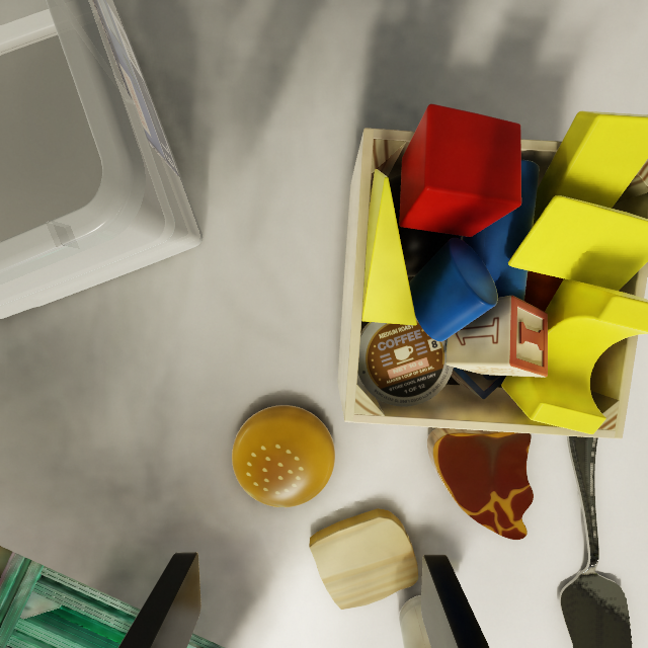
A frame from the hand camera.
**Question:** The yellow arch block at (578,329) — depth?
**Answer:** approximately 0.122 m

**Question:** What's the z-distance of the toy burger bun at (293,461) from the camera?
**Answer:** approximately 0.180 m

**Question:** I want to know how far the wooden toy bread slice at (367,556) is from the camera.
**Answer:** approximately 0.195 m

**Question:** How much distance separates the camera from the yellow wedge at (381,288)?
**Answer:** approximately 0.118 m

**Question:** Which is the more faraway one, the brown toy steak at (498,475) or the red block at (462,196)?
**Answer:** the brown toy steak

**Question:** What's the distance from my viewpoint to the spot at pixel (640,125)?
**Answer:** approximately 0.102 m

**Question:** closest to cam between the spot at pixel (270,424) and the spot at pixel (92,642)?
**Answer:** the spot at pixel (270,424)

